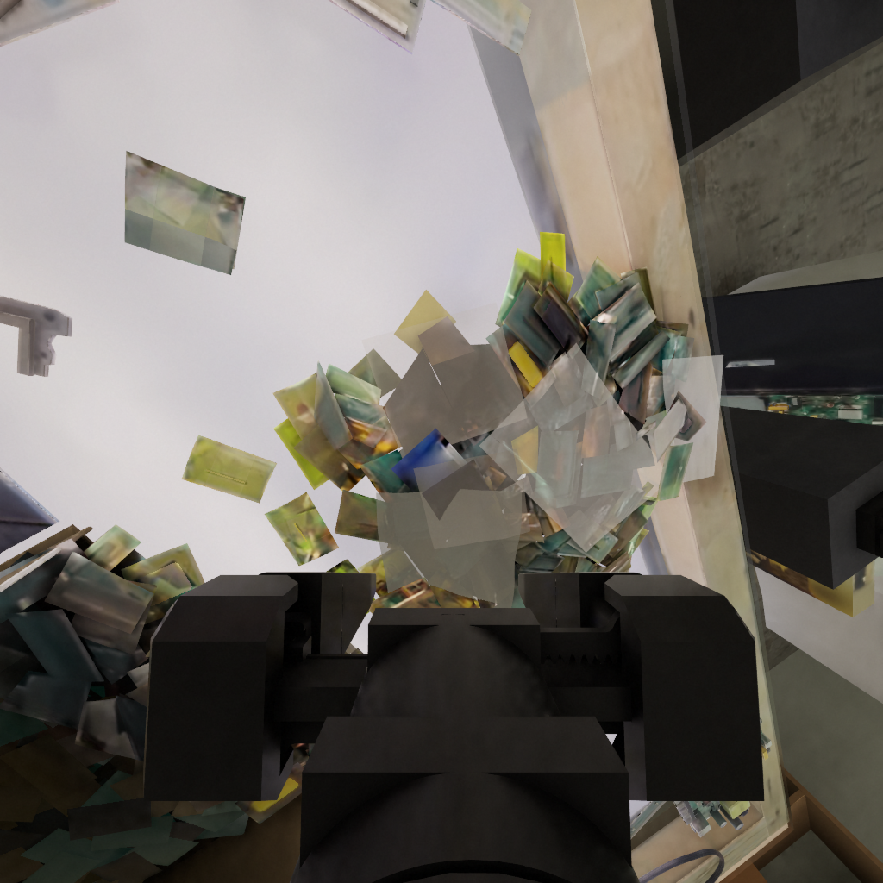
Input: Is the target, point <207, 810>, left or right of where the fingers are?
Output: Left.
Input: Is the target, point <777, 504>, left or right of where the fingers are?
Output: Right.
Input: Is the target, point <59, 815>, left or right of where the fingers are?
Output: Left.
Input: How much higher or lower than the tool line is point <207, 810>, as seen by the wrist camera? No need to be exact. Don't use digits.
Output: Down by sixteen centimetres.
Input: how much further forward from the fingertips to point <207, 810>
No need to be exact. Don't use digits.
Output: Three centimetres.
